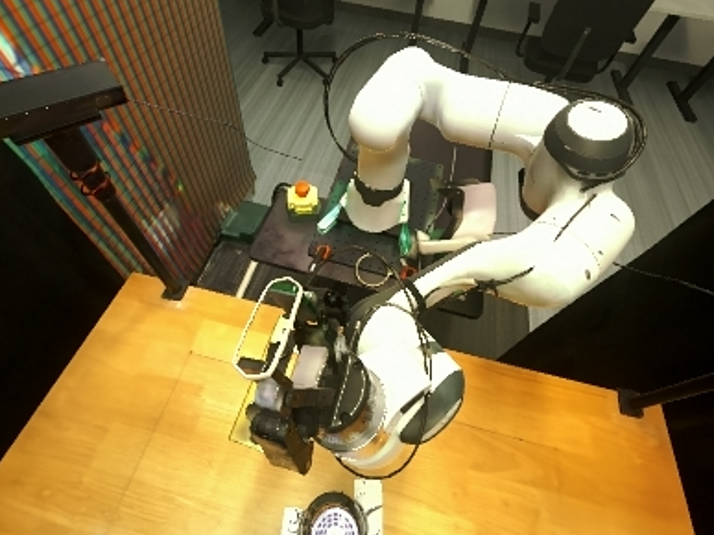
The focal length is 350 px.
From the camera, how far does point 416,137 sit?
1.196m

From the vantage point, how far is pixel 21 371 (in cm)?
72.0

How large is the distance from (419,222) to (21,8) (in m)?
0.971

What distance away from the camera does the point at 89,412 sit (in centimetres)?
66.7

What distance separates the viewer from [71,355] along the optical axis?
86.3cm

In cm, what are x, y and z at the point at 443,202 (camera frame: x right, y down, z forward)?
(25.9, -20.1, 104.4)

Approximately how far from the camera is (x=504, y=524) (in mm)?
632

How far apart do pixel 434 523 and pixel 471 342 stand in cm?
118.3

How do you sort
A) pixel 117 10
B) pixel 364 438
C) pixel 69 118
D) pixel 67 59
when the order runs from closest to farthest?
pixel 364 438 → pixel 69 118 → pixel 67 59 → pixel 117 10

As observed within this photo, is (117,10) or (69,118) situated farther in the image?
(117,10)

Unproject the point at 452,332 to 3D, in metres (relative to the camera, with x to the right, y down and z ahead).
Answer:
(0.469, 0.310, 1.745)

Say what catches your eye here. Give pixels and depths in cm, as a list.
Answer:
- stop button (307, 194): 92.4 cm

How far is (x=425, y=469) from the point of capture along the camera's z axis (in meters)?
0.665

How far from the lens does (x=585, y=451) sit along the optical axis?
0.704 metres

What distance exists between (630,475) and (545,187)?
581mm

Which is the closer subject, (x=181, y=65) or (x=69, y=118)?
(x=69, y=118)

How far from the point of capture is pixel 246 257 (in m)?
1.876

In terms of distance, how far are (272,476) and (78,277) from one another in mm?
698
